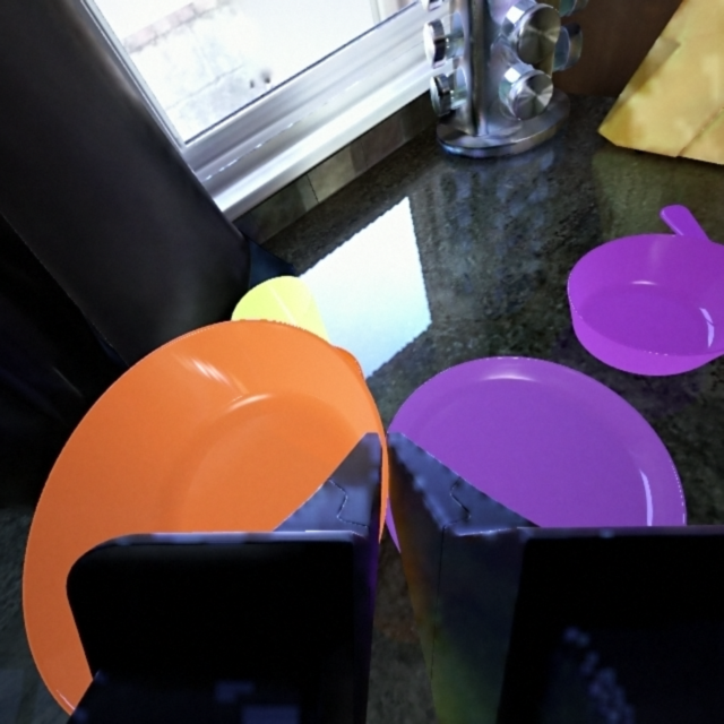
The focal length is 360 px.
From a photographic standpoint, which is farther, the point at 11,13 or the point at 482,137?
the point at 482,137

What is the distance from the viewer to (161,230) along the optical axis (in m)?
0.31

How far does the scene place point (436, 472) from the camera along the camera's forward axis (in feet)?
0.26

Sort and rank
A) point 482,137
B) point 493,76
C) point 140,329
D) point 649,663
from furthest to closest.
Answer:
point 482,137
point 493,76
point 140,329
point 649,663

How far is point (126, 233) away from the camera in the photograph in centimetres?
29.6

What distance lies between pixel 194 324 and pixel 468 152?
0.43 m

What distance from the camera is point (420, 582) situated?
0.07 meters

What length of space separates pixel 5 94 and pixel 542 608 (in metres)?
0.38

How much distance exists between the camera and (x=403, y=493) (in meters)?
0.08

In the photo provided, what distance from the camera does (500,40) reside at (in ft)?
1.35

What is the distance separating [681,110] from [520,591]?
526 mm

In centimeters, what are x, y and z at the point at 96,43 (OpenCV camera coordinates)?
(-18.9, -22.7, 25.4)

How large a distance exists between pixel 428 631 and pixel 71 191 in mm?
359

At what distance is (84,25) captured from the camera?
0.25 meters

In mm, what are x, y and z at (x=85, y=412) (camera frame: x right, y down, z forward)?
(-313, 57, 404)

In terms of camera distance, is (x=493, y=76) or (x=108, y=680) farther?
(x=493, y=76)

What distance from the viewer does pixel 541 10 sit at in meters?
0.36
